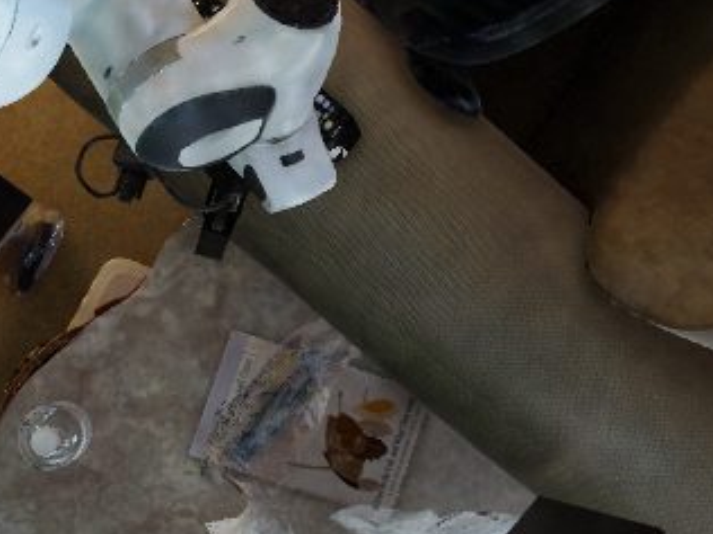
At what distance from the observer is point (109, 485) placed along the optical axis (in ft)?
4.04

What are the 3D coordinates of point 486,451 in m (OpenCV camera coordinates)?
(0.134, 0.198, 1.240)

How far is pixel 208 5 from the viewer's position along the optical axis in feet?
3.67

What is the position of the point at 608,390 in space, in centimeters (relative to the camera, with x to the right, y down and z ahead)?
(24.3, 12.3, 116.9)

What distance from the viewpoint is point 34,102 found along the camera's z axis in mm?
1793

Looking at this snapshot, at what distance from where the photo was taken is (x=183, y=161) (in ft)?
2.71

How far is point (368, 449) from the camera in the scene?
127.4 cm

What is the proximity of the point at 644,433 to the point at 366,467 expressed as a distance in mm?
291

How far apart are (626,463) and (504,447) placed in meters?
0.12

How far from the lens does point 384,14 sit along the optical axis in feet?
4.00

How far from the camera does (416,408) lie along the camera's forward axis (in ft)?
4.22

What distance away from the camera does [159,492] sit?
1240 mm
